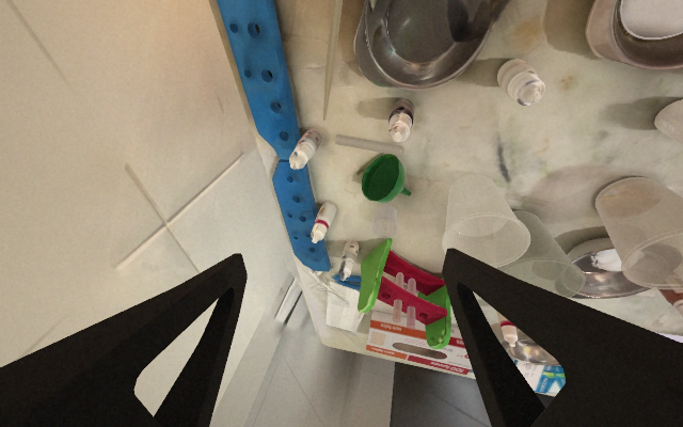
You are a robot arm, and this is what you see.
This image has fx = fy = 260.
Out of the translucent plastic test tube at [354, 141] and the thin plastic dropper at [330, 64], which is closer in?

Going with the thin plastic dropper.

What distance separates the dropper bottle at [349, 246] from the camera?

15.4 inches from the camera.

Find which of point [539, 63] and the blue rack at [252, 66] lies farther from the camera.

Looks like the blue rack at [252, 66].

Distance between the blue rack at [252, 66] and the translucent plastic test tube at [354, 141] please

Estimated: 4.8 inches.

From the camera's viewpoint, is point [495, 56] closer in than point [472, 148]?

Yes

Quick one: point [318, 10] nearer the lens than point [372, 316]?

Yes

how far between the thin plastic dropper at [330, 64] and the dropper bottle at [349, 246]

Somewhere around 9.5 inches.

